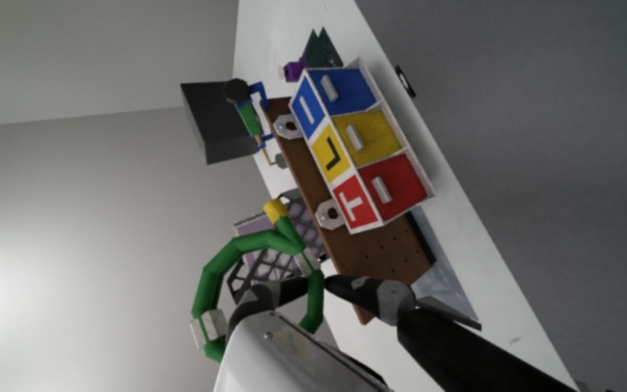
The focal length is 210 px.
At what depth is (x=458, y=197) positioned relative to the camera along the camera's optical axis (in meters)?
0.314

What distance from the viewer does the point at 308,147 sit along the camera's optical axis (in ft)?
1.134

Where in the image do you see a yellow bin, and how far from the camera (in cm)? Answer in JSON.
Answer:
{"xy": [361, 130], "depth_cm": 29.4}

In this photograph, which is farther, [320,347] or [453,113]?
[453,113]

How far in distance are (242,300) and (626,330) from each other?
0.389 metres

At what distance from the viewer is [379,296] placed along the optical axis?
0.117 meters

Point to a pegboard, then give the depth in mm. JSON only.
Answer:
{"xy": [403, 264], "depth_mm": 350}

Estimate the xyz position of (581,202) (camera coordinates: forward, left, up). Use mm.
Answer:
(216, -275, -6)

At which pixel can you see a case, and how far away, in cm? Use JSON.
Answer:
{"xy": [308, 106], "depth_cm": 30.7}

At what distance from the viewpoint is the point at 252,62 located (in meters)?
0.721

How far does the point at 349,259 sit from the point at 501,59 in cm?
29.9

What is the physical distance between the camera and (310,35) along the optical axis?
45.6 cm

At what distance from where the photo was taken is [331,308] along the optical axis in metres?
0.847

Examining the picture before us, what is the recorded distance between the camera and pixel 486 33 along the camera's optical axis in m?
0.234

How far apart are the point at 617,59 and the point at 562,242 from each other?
0.591 feet

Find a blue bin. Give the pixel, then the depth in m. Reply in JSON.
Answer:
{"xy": [331, 91], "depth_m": 0.279}

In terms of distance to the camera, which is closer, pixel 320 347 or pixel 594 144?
pixel 320 347

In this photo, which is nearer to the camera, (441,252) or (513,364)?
(513,364)

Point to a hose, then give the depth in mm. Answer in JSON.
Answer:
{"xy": [207, 290], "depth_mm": 138}

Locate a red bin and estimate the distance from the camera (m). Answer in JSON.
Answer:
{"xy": [391, 180], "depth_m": 0.287}

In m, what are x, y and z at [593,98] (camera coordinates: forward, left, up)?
(0.191, -0.254, 0.088)

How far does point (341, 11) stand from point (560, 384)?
49.6 centimetres

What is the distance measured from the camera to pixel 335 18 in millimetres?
391
